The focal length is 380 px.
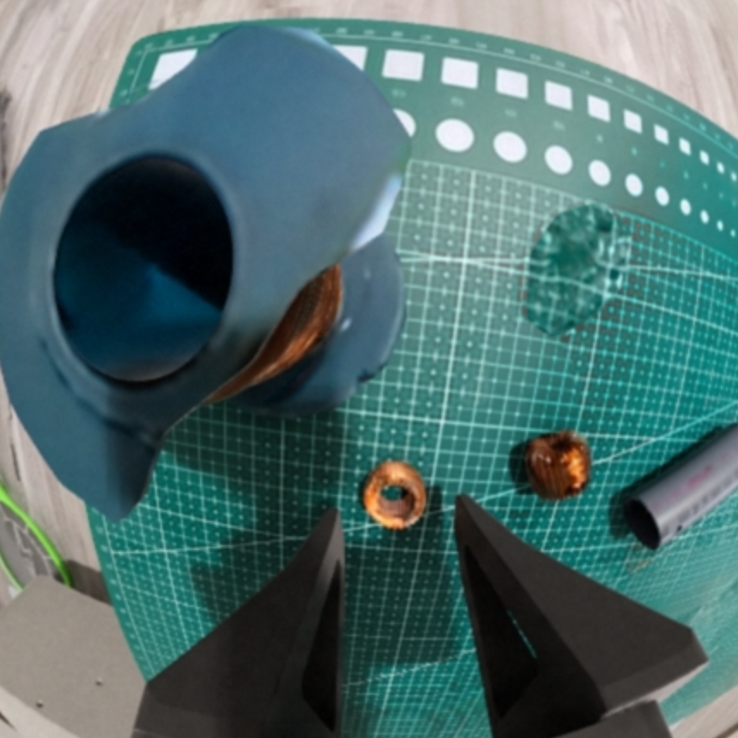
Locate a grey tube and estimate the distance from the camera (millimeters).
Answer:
[712, 468], 98 millimeters

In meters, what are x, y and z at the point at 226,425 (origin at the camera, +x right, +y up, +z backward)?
(-0.047, -0.018, -0.118)

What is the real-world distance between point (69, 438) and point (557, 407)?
5.15 inches

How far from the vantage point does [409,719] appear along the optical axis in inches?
5.68

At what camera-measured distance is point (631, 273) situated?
4.16 inches

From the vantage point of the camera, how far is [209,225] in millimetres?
76

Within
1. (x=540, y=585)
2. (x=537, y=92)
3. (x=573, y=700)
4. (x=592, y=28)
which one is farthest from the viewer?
(x=592, y=28)

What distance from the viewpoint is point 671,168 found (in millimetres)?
95

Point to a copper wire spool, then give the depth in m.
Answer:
(269, 152), 0.037 m

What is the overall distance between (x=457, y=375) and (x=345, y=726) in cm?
20.9

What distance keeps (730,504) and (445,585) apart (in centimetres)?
16.1

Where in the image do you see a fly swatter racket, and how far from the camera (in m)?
(31, 538), 0.410 m

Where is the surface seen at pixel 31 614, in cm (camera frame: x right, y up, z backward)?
(-41.5, -29.0, -25.5)

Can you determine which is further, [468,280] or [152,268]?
[468,280]

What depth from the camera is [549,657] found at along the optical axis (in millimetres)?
40

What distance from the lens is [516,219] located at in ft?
0.345

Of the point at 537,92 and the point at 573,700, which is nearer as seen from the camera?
the point at 573,700

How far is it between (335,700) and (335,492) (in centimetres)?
6.7

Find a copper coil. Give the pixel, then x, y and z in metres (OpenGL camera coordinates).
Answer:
[414,507], at (0.013, -0.042, -0.107)

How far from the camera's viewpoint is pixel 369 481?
0.110 metres

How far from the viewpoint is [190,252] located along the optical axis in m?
0.080
